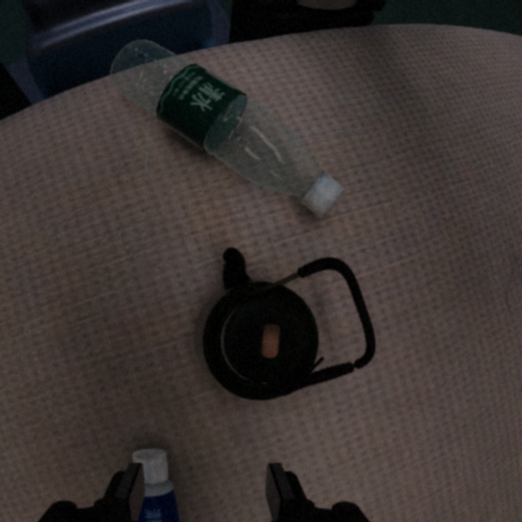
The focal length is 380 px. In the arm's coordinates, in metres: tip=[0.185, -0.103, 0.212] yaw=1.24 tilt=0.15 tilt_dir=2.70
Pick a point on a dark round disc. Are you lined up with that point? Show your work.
Dark round disc: pixel (267, 330)
Where the gripper would land: (203, 420)
Gap right in the image ≈ 0.041 m
Gap up in the image ≈ 0.080 m
Image right, in the arm's axes = (cos(yaw), sin(yaw)) = (cos(1.24), sin(1.24)) = (0.325, 0.946)
Image up, in the arm's axes = (-sin(yaw), cos(yaw)) = (-0.946, 0.325)
Move = gap right · image right + gap up · image up = 0.041 · (0.325, 0.946) + 0.080 · (-0.946, 0.325) = (-0.062, 0.065) m
Target = tip + move = (0.185, -0.103) + (-0.062, 0.065) = (0.123, -0.038) m
Length of the move = √((-0.062)² + 0.065²) = 0.090 m
Lined up (within 0.02 m)? 0.090 ≥ 0.02, so no
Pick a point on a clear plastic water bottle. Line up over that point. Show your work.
Clear plastic water bottle: pixel (196, 94)
Where the gripper would land: (203, 420)
Gap right in the image ≈ -0.006 m
Gap up in the image ≈ 0.262 m
Image right, in the arm's axes = (cos(yaw), sin(yaw)) = (cos(1.24), sin(1.24)) = (0.325, 0.946)
Image up, in the arm's axes = (-sin(yaw), cos(yaw)) = (-0.946, 0.325)
Move = gap right · image right + gap up · image up = -0.006 · (0.325, 0.946) + 0.262 · (-0.946, 0.325) = (-0.250, 0.079) m
Target = tip + move = (0.185, -0.103) + (-0.250, 0.079) = (-0.065, -0.024) m
Length of the move = √((-0.250)² + 0.079²) = 0.262 m
Lined up before the move (within 0.02 m)? 0.262 ≥ 0.02, so no
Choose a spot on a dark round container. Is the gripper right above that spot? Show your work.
Dark round container: pixel (211, 338)
Where the gripper would land: (203, 420)
Gap right in the image ≈ 0.005 m
Gap up in the image ≈ 0.074 m
Image right, in the arm's axes = (cos(yaw), sin(yaw)) = (cos(1.24), sin(1.24)) = (0.325, 0.946)
Image up, in the arm's axes = (-sin(yaw), cos(yaw)) = (-0.946, 0.325)
Move = gap right · image right + gap up · image up = 0.005 · (0.325, 0.946) + 0.074 · (-0.946, 0.325) = (-0.068, 0.029) m
Target = tip + move = (0.185, -0.103) + (-0.068, 0.029) = (0.117, -0.074) m
Length of the move = √((-0.068)² + 0.029²) = 0.074 m
Lined up (within 0.02 m)? 0.074 ≥ 0.02, so no
